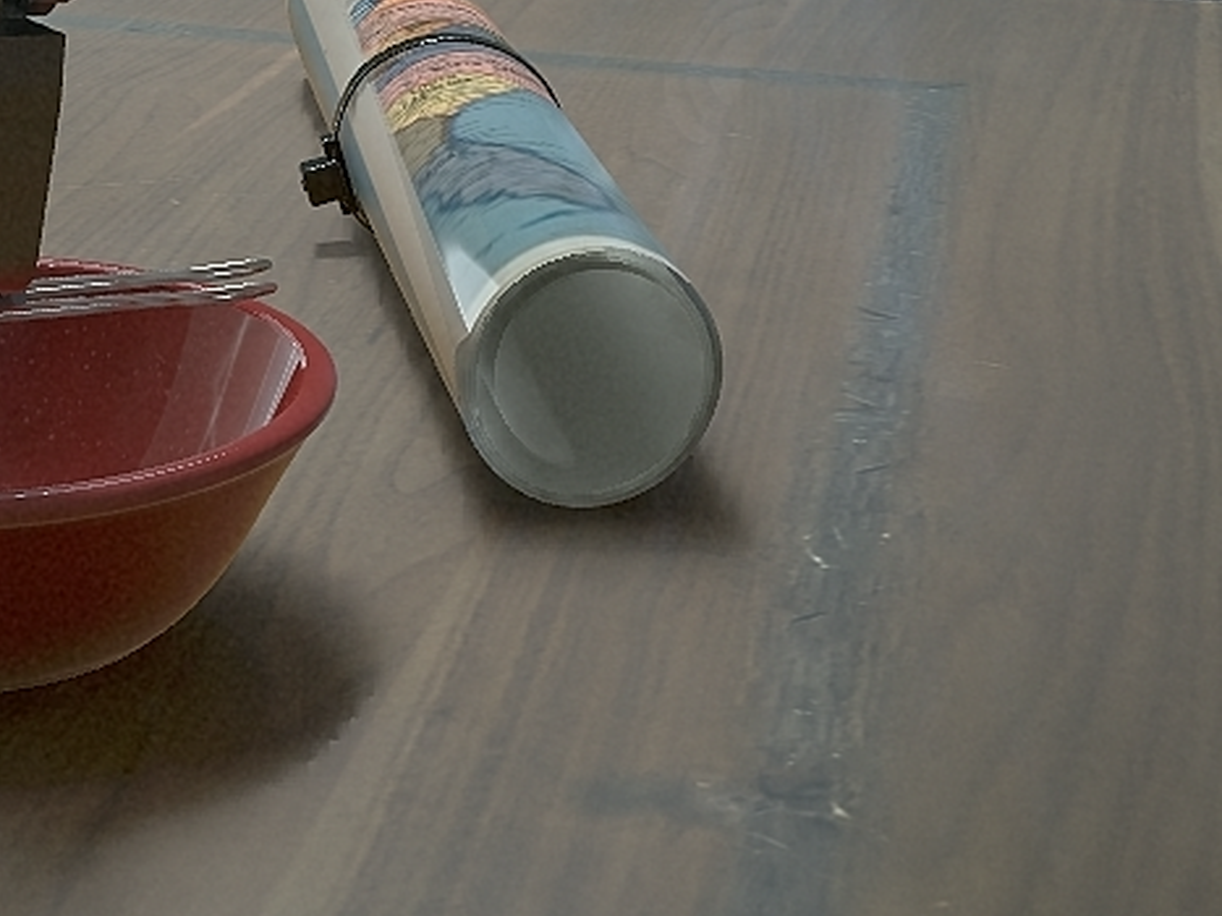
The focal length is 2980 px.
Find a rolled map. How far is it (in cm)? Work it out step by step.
Position in the image: (548, 294)
Edge pixels: (392, 274), (581, 138)
Size in pixels = sqrt((581 - 392)^2 + (274 - 138)^2) = 233 px
Real size: about 6.2 cm
Distance from the camera = focal length * real size / size in pixels = 2980 * 6.2 / 233 = 79.3 cm
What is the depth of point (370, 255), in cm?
88.4
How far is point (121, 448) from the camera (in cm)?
66.4
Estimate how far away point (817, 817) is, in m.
0.54
